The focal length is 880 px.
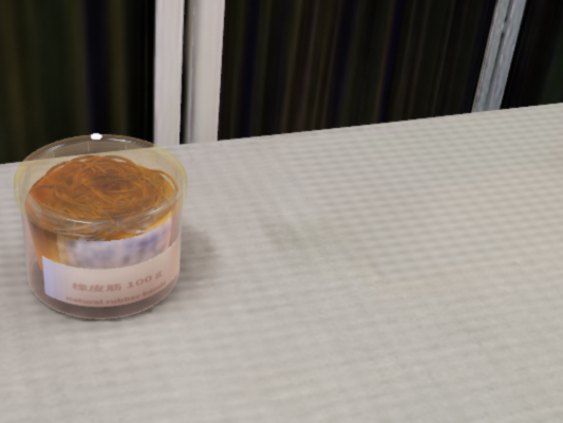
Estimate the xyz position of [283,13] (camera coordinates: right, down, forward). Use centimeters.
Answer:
(0.2, -18.7, 83.2)

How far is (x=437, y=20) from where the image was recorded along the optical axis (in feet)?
3.38

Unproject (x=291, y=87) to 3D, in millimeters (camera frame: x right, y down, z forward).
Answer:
(10, -125, 891)

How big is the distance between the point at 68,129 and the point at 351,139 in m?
0.30

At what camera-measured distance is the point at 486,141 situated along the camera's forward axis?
0.62 meters

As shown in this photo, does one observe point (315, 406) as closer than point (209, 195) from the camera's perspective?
Yes

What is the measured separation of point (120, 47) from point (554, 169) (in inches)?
14.78

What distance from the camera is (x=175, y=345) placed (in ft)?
1.39

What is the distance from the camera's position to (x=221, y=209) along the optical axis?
0.52m

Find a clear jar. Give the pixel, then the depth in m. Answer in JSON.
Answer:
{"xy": [146, 274], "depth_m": 0.425}

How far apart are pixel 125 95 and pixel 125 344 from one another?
1.317ft

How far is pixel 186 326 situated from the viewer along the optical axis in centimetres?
43.5

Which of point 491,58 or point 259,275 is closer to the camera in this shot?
point 259,275

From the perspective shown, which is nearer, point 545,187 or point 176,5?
point 545,187

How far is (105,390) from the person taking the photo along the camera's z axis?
0.40 metres

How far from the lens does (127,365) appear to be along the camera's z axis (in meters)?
0.41

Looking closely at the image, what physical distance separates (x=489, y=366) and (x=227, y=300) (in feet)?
0.44

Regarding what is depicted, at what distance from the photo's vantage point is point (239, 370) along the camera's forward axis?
41.3 centimetres
